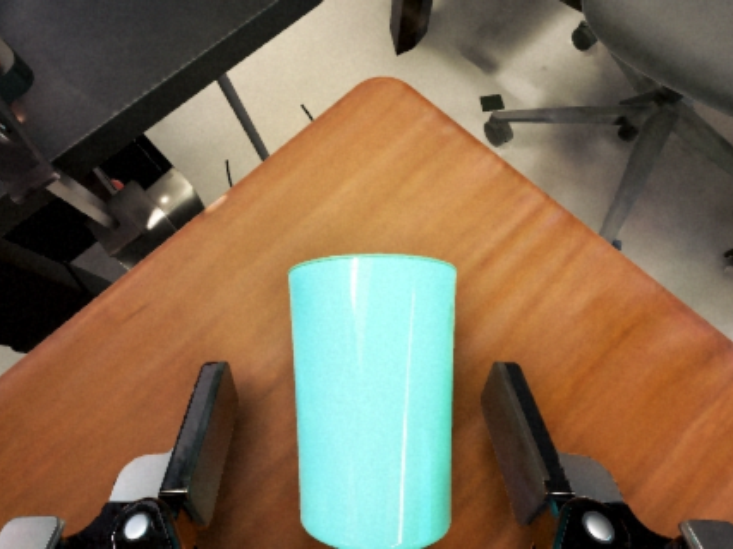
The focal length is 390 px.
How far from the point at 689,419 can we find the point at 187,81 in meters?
0.243

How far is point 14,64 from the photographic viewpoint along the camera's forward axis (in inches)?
6.51

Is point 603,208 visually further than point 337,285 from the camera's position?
Yes

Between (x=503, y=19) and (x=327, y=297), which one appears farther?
(x=503, y=19)

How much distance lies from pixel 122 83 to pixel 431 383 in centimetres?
19.1

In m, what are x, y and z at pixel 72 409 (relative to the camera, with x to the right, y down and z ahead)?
(-0.099, 0.045, 0.126)

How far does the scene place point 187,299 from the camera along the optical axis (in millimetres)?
138

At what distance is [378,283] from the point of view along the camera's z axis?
0.301 feet

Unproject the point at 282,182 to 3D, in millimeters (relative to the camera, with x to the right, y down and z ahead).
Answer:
(-34, -36, 152)

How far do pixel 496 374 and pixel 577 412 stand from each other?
0.129 ft

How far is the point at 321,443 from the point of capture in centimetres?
9.1

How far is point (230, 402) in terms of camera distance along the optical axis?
0.378 ft

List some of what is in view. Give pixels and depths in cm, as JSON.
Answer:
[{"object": "turquoise cup", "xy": [385, 402], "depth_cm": 8.9}]

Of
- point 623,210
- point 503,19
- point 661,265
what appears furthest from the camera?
point 503,19

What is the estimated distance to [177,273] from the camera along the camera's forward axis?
140 millimetres

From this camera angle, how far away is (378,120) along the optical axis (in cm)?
16.1

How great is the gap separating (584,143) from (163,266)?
3.840 ft

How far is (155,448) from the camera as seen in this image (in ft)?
0.405
